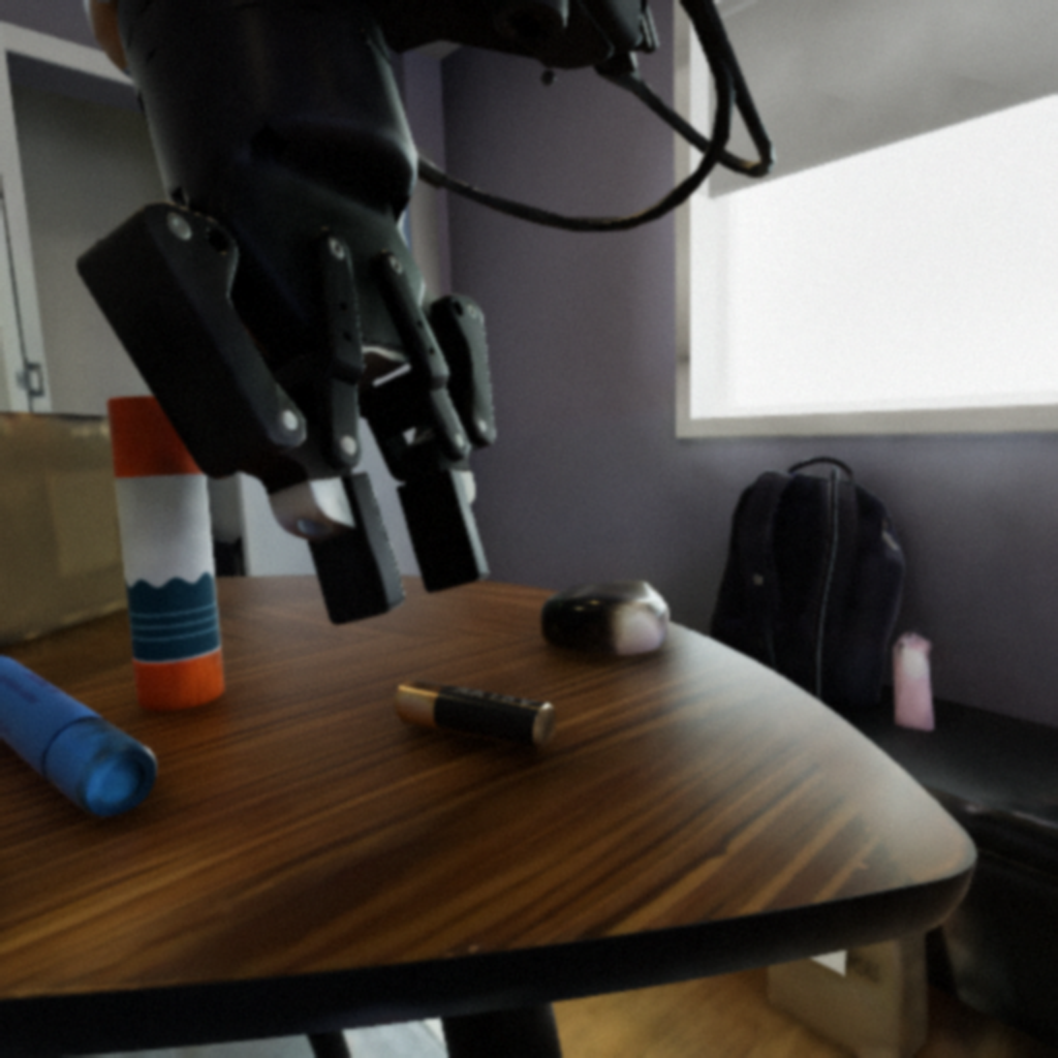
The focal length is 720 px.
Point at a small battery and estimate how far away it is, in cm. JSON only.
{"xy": [428, 703], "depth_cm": 20.8}
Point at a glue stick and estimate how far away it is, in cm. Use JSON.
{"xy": [151, 567], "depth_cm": 23.2}
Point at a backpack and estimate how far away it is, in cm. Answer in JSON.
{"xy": [778, 575], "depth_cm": 164.1}
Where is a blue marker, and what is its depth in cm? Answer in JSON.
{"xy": [52, 709], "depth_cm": 19.5}
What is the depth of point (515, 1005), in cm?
12.8
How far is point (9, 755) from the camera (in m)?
0.210
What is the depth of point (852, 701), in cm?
157.4
